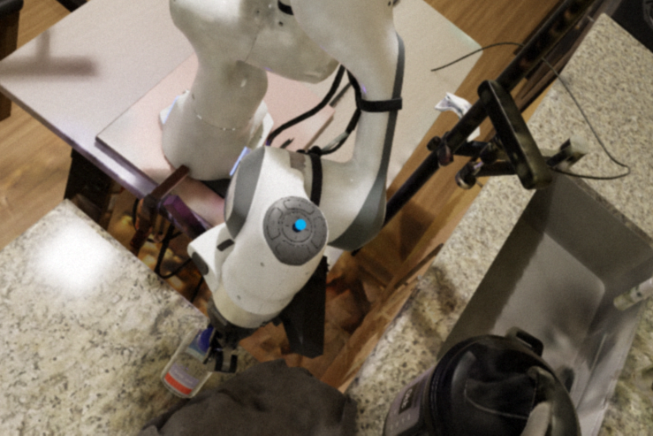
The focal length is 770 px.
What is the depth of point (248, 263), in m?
0.79
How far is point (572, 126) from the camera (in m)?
1.88
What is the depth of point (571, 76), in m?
1.98
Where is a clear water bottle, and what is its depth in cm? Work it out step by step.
Position in the image: (180, 381)
Opposite edges: (175, 351), (211, 374)
Apparent size = √((211 - 175)² + (374 - 351)²) = 43 px
Real size ≈ 5.9 cm
Depth = focal length · real size / apparent size = 770 · 5.9 / 43 = 105.7 cm
